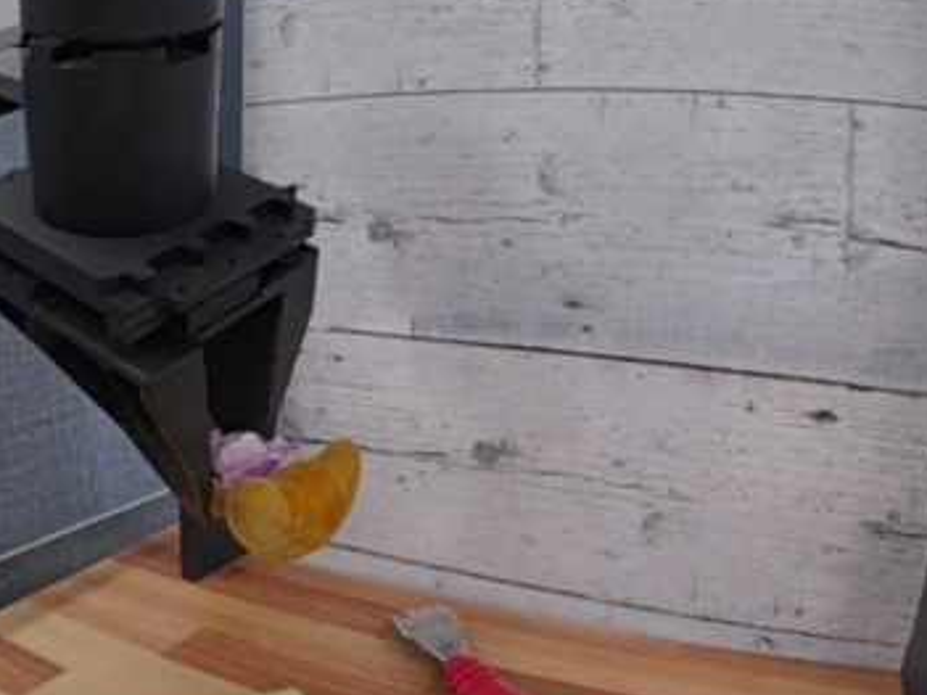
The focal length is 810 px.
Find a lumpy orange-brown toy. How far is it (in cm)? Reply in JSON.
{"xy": [289, 500], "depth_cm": 26.3}
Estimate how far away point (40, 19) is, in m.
0.17
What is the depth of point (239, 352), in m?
0.27
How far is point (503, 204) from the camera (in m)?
0.32
